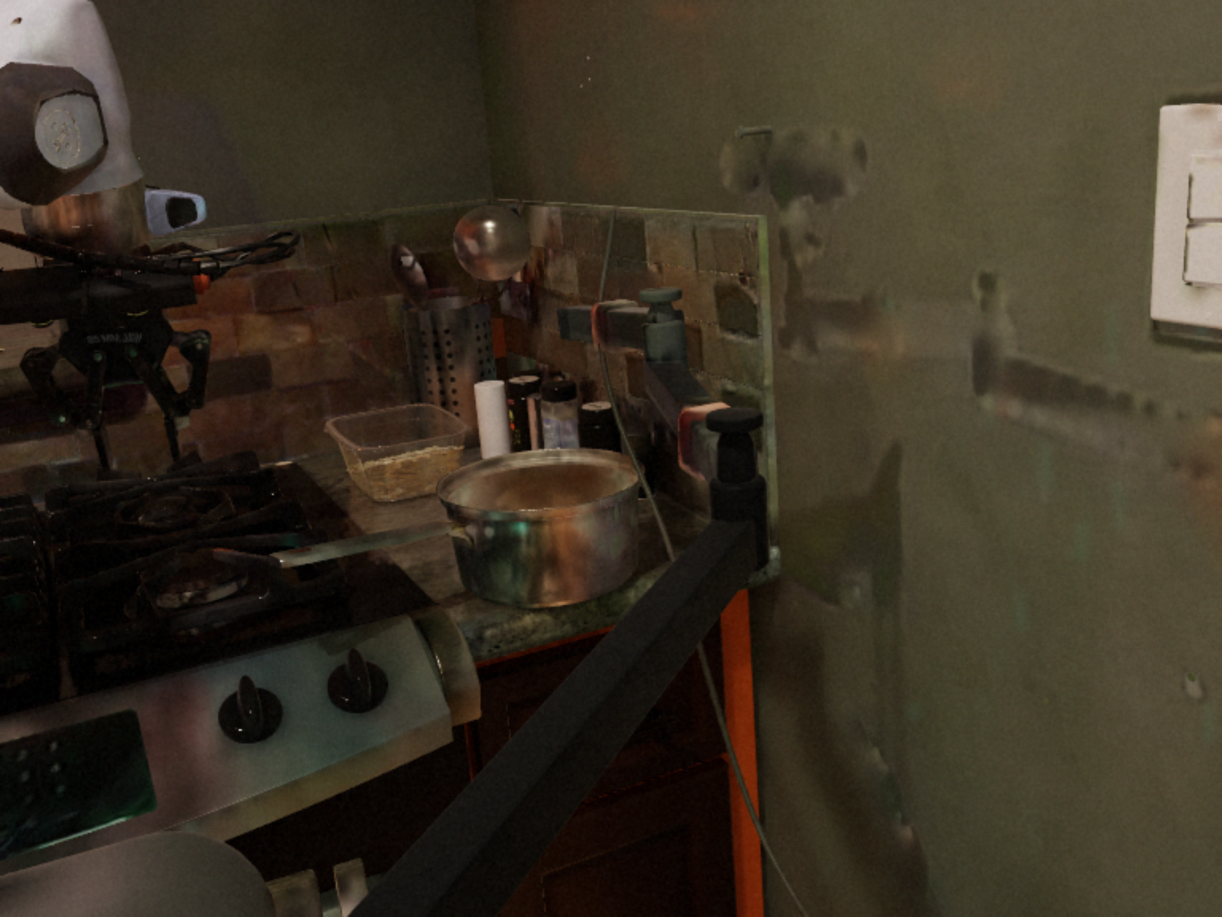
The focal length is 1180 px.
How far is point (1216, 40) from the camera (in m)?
0.61
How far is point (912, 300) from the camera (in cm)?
85.4
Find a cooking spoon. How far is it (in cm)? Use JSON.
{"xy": [411, 287], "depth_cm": 144.8}
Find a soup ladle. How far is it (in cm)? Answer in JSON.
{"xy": [486, 244], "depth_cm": 133.9}
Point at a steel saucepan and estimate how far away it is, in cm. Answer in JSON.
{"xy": [557, 515], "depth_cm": 93.9}
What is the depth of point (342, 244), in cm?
147.6
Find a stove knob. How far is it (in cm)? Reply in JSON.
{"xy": [347, 685], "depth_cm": 89.9}
